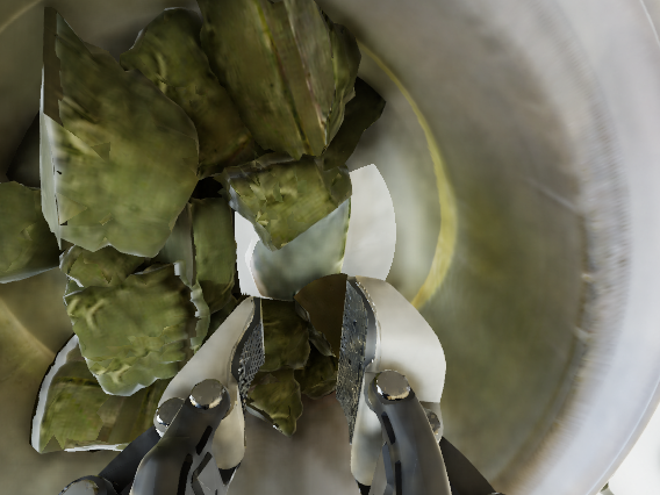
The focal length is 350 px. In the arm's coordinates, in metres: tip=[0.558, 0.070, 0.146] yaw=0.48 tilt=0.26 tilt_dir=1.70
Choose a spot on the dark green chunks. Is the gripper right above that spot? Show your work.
Dark green chunks: at (266, 43)
Spot straight below the gripper: (296, 253)
Error right in the picture ~ -0.012 m
Error up in the picture ~ 0.086 m
Picture right, in the arm's axes = (cos(yaw), sin(yaw)) = (cos(0.48), sin(0.48)) = (0.887, 0.462)
Picture up, in the arm's axes = (-sin(yaw), cos(yaw)) = (-0.462, 0.887)
Move = error right * picture right + error up * picture up = -0.012 * (0.887, 0.462) + 0.086 * (-0.462, 0.887) = (-0.050, 0.071) m
Target = tip + move = (0.558, 0.070) + (-0.050, 0.071) = (0.508, 0.141) m
Distance to move = sqrt((-0.050)**2 + 0.071**2) = 0.087 m
Lined up (within 0.02 m)? 0.087 >= 0.02, so no
